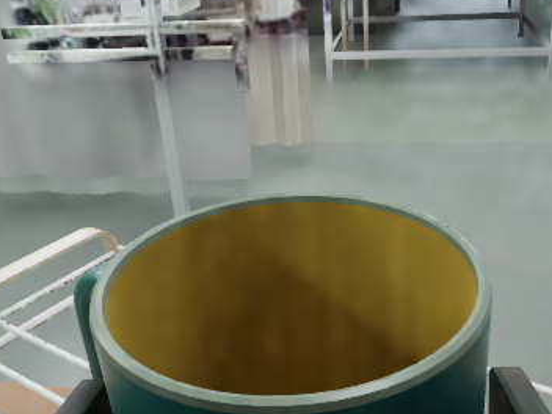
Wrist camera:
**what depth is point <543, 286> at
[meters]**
I'd estimate 1.814 m.

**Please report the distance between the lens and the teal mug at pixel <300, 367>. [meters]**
I'd estimate 0.184 m.

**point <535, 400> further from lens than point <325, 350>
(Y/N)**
N

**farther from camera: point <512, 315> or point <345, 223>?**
Point <512, 315>, it's more distant.

